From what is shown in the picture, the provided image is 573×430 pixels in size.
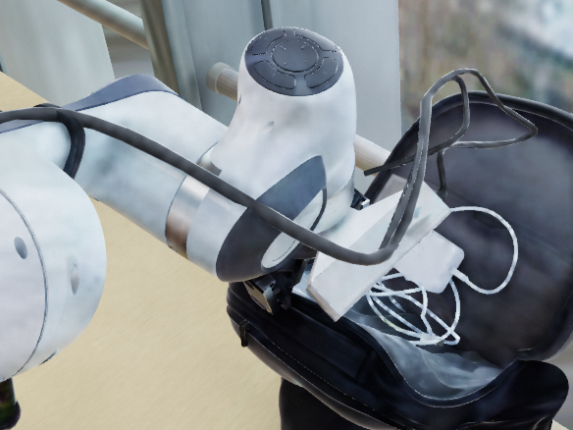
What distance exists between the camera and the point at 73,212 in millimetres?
532

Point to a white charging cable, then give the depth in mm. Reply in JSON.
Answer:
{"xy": [439, 342], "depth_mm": 1125}

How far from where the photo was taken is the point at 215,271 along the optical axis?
0.725 meters

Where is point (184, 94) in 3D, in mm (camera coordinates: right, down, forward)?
(-146, -172, 1509)

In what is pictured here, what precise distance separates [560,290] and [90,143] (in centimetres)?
55.3

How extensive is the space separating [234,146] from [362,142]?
2.245 ft

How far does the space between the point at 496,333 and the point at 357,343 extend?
0.209 m

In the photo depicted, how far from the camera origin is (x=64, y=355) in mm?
1404

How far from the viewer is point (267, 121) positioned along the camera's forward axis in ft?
2.315

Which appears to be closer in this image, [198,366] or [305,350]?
[305,350]

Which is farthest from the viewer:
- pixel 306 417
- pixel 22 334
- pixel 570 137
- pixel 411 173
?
pixel 306 417

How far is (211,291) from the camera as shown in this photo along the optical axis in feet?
4.807

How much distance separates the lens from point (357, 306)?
117.1 centimetres

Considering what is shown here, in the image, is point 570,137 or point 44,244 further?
point 570,137

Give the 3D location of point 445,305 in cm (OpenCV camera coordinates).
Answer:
(17.5, 10.0, 115.4)

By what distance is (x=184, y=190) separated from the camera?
28.00 inches

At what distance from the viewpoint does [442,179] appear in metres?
0.870

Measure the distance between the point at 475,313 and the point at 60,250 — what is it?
2.275 feet
